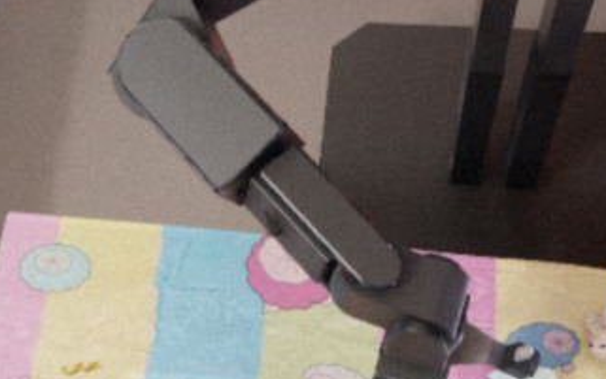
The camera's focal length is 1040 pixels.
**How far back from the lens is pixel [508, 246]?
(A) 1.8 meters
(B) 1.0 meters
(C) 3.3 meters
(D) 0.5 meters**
A

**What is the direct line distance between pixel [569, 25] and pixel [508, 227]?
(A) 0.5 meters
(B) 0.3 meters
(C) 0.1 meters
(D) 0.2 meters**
A

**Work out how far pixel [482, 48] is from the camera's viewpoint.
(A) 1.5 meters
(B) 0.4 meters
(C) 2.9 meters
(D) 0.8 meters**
A

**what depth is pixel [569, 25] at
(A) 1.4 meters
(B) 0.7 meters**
A

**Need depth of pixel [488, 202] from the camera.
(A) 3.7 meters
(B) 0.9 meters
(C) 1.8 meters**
C

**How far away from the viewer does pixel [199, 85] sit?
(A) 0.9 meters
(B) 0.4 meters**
A

